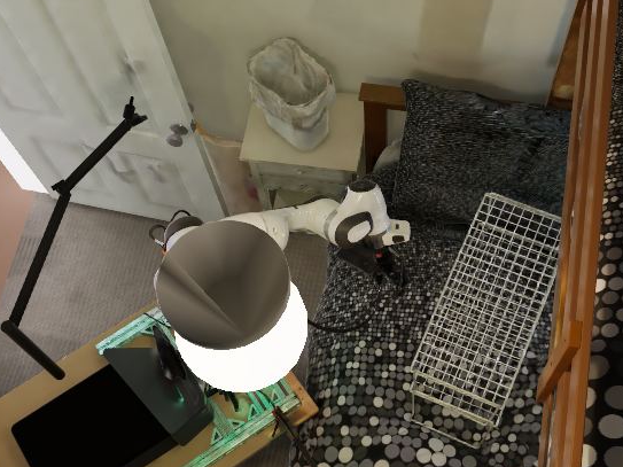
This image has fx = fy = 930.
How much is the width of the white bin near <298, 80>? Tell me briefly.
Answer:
0.33 metres, roughly.
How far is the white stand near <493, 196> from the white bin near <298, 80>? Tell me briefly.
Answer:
0.85 metres or so.
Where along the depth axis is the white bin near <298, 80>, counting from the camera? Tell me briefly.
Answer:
About 3.07 metres.
